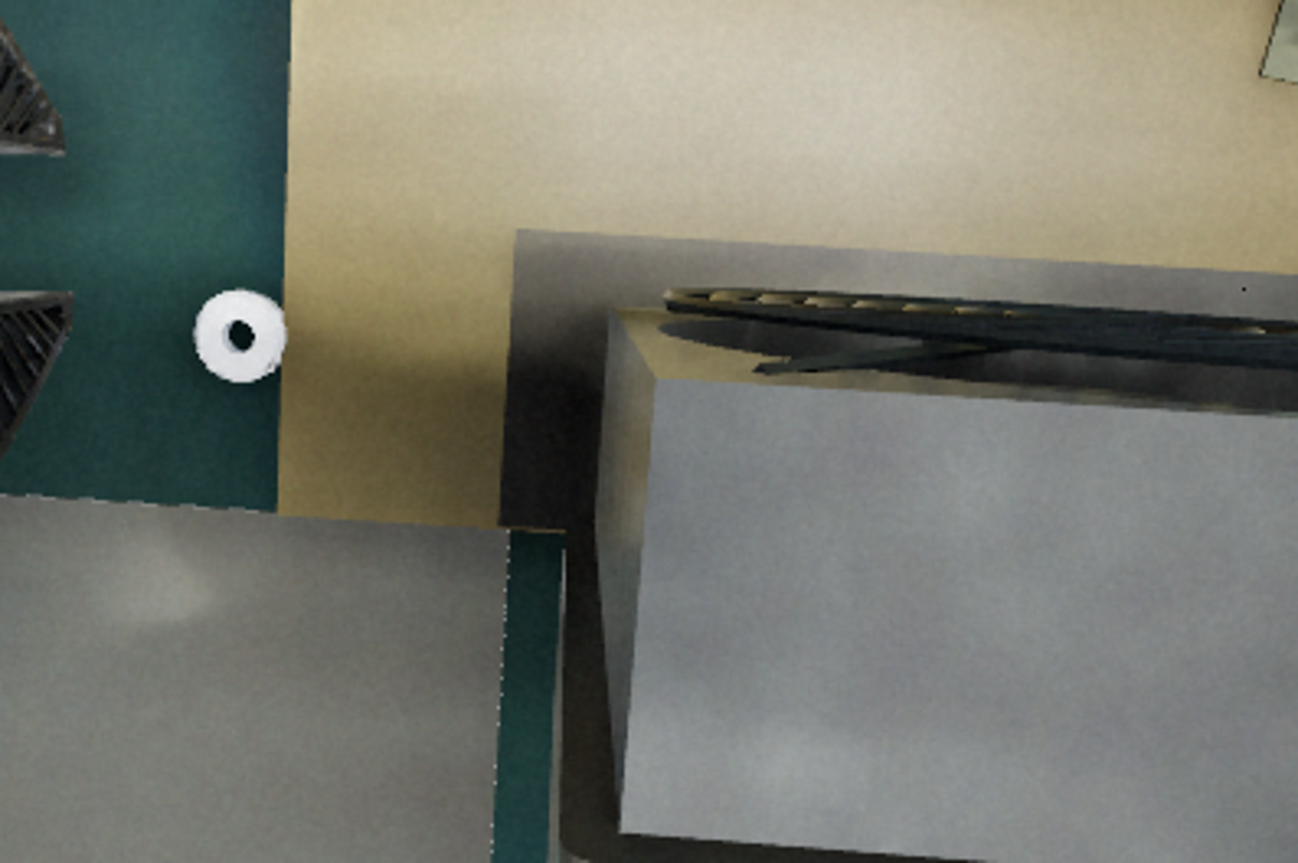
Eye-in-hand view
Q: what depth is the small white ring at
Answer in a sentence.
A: It's about 22.5 centimeters away.
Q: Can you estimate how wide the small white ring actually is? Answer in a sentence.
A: It measures about 1.6 centimeters.
